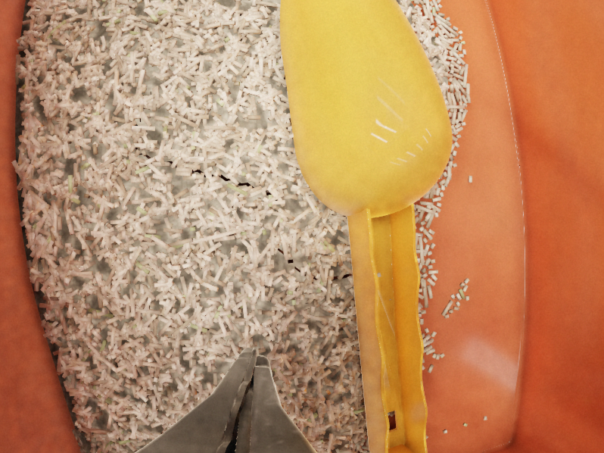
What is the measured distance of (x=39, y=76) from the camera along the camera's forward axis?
0.148 meters

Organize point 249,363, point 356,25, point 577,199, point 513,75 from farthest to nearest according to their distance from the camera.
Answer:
point 513,75 > point 577,199 > point 356,25 > point 249,363

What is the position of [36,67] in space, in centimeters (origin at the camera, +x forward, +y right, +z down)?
(14.7, -10.8, -6.9)

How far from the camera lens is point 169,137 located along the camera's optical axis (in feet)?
0.511

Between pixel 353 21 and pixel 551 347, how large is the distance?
17.5 cm

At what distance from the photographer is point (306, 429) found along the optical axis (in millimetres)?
174

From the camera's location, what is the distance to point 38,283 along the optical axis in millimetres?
147

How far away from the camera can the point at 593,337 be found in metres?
0.160

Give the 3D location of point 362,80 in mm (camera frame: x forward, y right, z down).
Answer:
(135, 20, -48)

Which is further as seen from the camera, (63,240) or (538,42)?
(538,42)

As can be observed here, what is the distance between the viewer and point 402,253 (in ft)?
0.566

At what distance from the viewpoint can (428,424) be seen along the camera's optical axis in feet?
0.645

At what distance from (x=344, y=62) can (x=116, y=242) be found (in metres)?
0.105

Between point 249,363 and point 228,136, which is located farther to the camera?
point 228,136

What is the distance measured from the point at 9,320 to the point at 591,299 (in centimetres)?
24.0

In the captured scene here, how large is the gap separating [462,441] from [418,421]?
5.6 cm

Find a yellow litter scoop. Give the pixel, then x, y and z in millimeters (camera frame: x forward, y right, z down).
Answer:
[337, 96], at (138, 12, -43)

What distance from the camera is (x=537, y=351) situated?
7.67 inches
